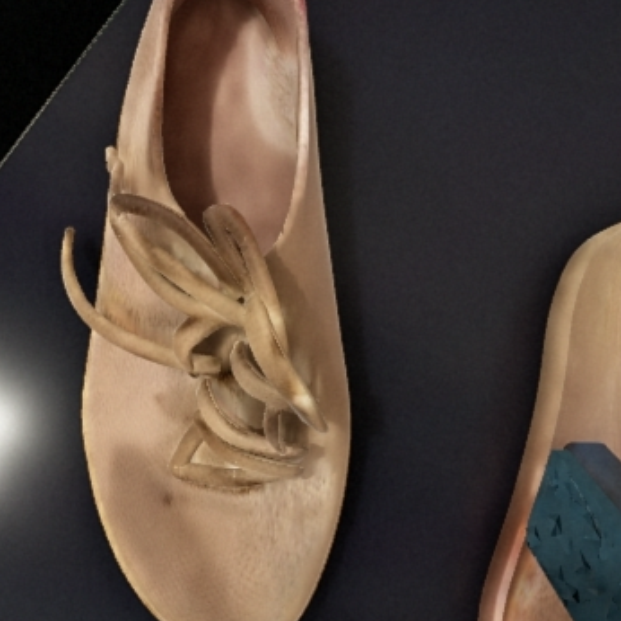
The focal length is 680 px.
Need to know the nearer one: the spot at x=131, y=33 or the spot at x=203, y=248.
The spot at x=203, y=248
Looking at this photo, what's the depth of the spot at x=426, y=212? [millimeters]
214mm
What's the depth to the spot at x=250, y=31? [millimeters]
197mm
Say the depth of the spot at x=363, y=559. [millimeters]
193mm
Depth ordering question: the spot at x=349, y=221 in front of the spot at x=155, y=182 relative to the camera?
No
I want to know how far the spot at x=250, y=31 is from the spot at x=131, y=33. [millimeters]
40mm
